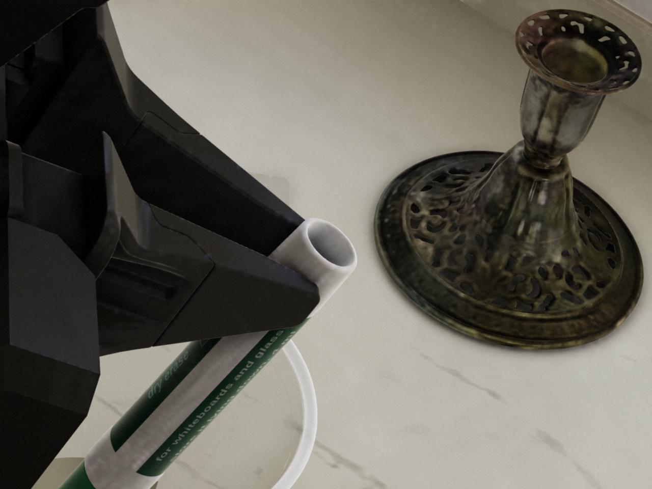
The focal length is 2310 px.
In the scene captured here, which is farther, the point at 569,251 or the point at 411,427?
the point at 569,251

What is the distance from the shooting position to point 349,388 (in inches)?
28.46

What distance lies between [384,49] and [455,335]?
146 mm

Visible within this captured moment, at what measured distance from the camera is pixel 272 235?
53.1cm

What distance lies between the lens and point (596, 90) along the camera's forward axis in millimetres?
713

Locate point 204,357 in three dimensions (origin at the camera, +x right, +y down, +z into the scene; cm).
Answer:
(-2.8, 2.6, 53.9)

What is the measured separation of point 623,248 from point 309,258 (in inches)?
11.51

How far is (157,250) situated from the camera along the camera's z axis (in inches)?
18.97

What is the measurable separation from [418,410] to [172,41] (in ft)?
0.608

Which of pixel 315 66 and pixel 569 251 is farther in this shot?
pixel 315 66

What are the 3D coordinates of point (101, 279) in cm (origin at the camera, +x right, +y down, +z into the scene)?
(-4.8, 0.8, 49.3)

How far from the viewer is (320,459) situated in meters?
0.699

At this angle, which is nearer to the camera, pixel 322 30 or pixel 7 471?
pixel 7 471

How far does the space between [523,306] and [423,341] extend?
0.042 meters

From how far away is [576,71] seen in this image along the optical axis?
0.745 metres

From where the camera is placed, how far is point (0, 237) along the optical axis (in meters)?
0.432

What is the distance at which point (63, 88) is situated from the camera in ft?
1.653
